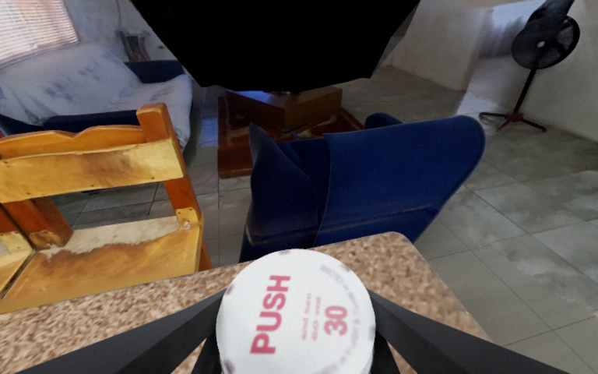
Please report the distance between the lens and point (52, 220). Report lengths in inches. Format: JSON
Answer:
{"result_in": 24.7}
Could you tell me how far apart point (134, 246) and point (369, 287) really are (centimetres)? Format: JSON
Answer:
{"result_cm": 58.9}
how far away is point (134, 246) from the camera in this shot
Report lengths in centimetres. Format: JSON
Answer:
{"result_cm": 64.2}
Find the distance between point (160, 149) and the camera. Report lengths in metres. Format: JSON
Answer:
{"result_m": 0.576}
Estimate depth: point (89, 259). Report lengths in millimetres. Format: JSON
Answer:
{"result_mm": 613}
